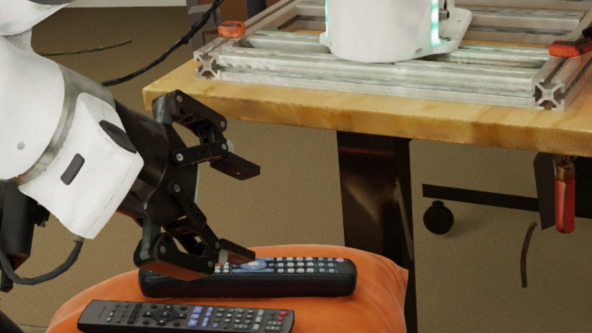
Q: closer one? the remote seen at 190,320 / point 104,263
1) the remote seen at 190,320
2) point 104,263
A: 1)
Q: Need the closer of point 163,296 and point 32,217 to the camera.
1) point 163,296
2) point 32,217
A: 2)
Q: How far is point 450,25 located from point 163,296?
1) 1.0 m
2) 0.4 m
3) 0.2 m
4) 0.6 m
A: 4)
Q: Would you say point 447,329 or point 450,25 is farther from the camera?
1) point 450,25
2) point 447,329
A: 2)
